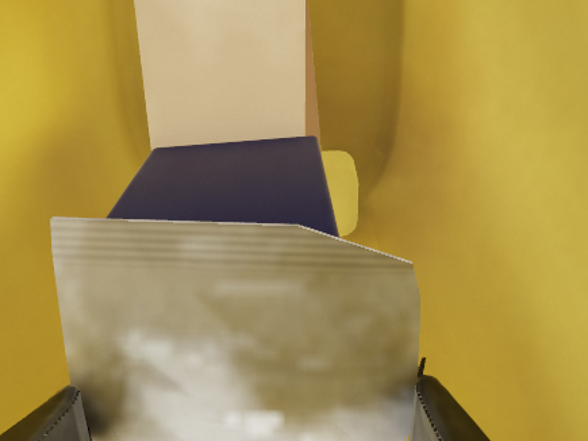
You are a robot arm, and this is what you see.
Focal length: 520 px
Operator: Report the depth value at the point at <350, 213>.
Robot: 0.323 metres
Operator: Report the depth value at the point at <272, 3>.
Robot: 0.168 metres
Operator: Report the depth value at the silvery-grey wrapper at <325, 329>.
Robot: 0.084 metres
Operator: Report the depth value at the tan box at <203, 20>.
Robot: 0.170 metres
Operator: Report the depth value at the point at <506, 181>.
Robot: 0.167 metres
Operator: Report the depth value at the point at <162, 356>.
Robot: 0.088 metres
